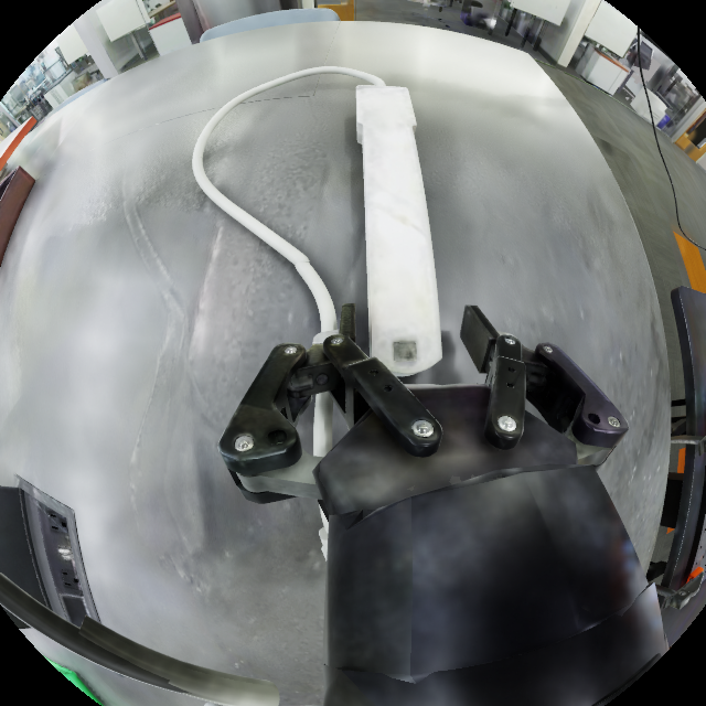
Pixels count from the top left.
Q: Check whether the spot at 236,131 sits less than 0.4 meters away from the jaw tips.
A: Yes.
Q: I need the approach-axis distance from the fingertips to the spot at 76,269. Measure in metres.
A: 0.057 meters more.
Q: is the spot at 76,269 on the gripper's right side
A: No.
